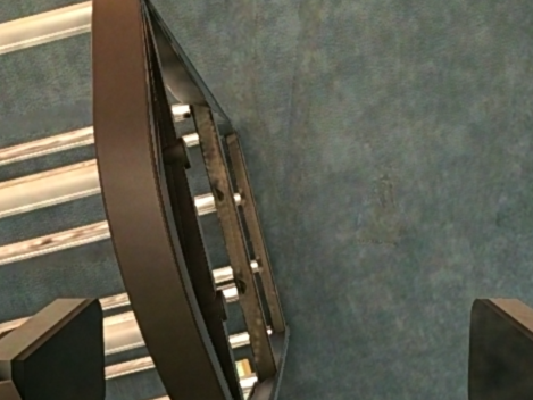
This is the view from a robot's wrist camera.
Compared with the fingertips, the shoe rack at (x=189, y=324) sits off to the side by 2.4 cm to the left.
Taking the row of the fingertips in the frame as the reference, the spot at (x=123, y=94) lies above it.
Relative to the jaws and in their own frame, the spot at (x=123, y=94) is 4.2 cm to the left, 5.0 cm up and 6.3 cm forward.
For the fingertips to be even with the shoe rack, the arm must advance 4.7 cm.
